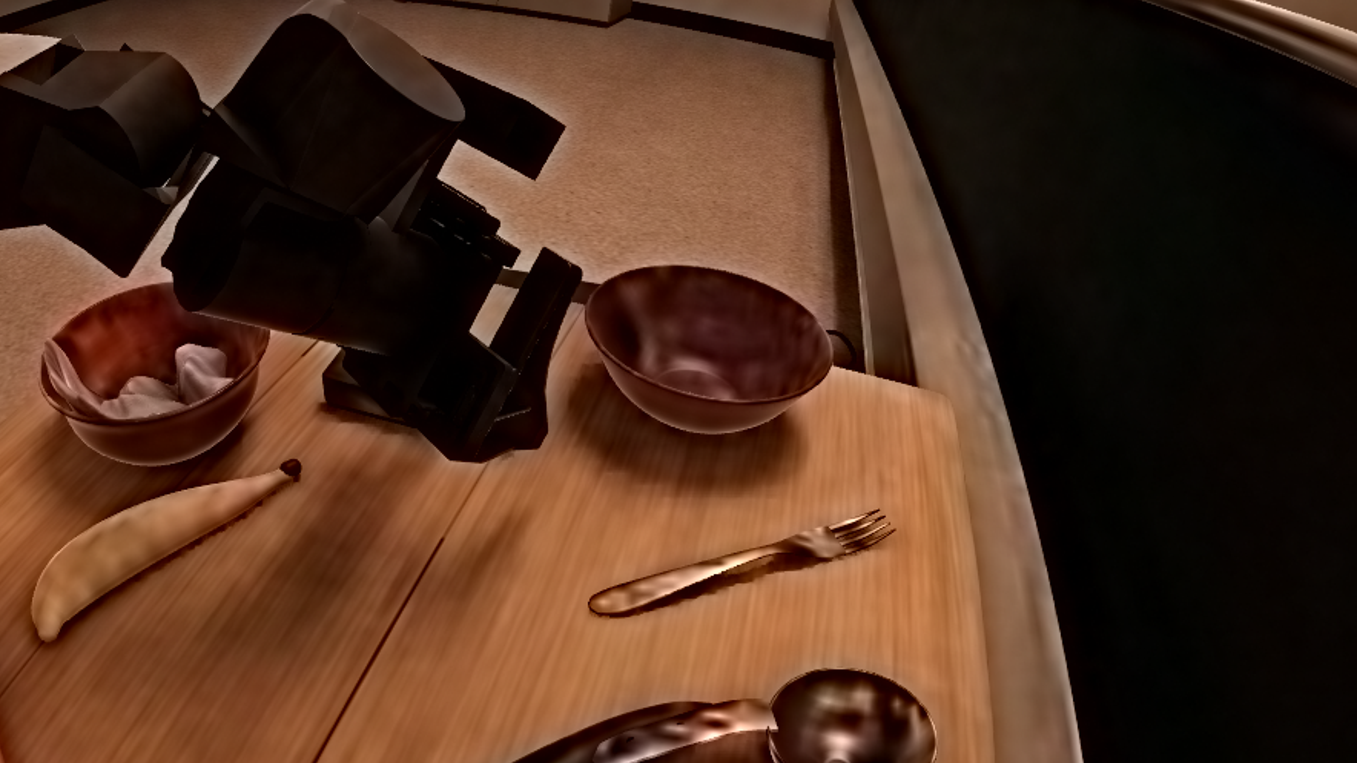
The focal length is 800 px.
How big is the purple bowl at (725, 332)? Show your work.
True size ≈ 15.1 cm
Opposite edges: (586, 326), (827, 374)
Size in the image = √((827 − 586)² + (374 − 326)²) = 246 px
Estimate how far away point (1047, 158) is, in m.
0.765
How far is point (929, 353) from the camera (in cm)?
82.4
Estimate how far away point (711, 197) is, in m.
2.054
